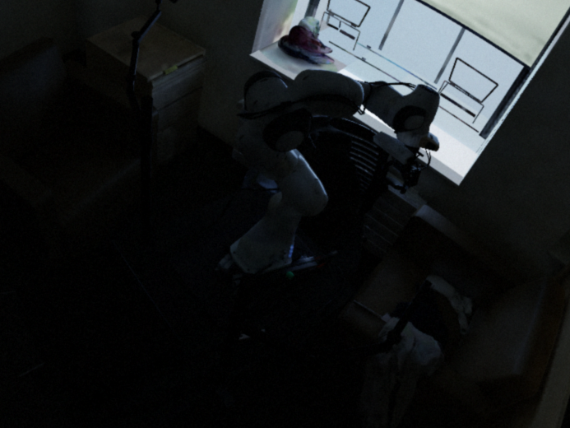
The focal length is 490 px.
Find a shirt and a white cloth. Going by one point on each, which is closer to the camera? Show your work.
Shirt: at (392, 388), depth ~ 174.4 cm
White cloth: at (461, 301), depth ~ 222.3 cm
Depths: 174.4 < 222.3
Closer: shirt
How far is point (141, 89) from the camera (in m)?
2.157
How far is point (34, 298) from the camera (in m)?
1.283
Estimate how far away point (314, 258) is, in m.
1.740
